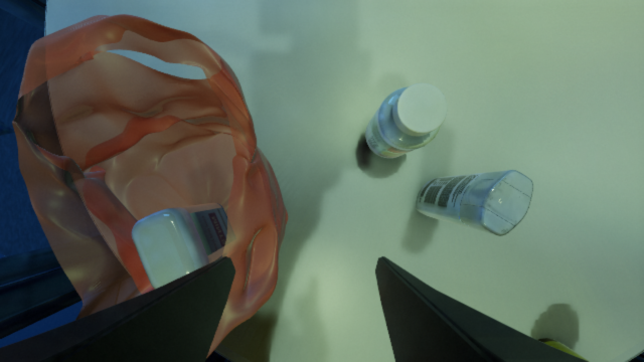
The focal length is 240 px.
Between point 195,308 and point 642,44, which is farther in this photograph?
point 642,44

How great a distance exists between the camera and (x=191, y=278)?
0.08 m

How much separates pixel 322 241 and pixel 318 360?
0.13m

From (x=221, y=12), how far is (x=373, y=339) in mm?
422

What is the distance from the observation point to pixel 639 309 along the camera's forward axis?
0.28 metres

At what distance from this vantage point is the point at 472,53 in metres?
0.29

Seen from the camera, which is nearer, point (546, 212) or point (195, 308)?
point (195, 308)

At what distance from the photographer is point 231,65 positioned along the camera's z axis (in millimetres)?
287

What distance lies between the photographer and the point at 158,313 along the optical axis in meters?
0.06

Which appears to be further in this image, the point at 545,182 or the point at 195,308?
the point at 545,182

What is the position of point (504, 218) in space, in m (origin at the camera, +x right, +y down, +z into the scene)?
(0.123, 0.025, 0.163)

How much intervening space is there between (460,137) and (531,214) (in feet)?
0.40

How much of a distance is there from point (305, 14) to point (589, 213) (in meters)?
0.41

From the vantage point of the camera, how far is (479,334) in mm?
46

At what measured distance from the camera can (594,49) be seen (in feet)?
0.94

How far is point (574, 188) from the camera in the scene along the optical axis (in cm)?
28.2

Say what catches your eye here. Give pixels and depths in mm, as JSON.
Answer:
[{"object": "white container", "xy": [451, 191], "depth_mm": 210}]

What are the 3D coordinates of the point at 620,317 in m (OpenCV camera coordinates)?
(0.342, 0.156, 0.277)
